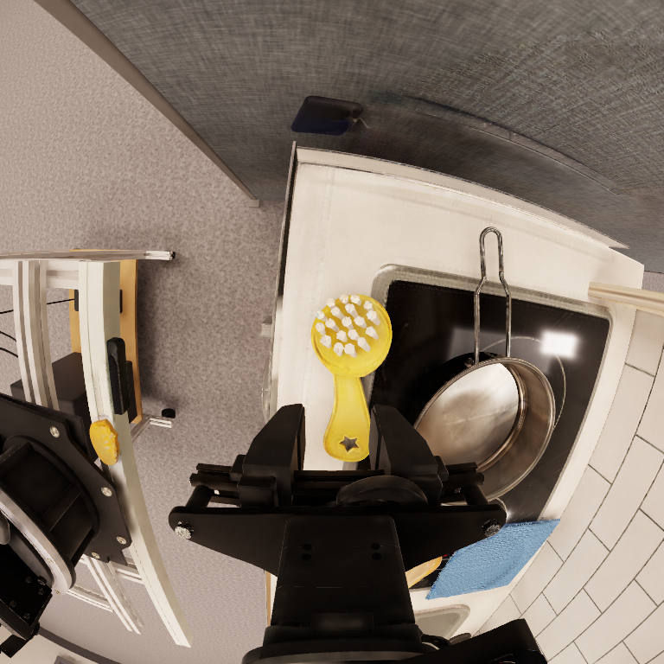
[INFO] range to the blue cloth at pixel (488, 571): 0.231 meters
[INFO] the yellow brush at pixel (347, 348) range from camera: 0.148 meters
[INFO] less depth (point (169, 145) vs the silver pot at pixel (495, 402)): the silver pot at pixel (495, 402)
